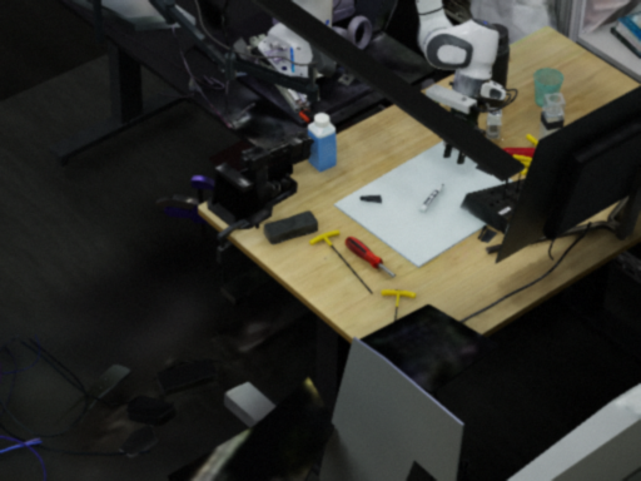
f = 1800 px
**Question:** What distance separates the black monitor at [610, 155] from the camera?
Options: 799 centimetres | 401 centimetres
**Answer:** 401 centimetres

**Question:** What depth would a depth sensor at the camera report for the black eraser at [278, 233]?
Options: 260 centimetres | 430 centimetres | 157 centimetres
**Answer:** 430 centimetres

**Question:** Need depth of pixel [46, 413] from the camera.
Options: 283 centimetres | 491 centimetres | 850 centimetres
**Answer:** 491 centimetres

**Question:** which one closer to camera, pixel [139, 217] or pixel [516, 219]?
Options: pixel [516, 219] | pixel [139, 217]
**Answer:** pixel [516, 219]

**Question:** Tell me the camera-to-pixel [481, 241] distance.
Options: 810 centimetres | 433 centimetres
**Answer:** 433 centimetres

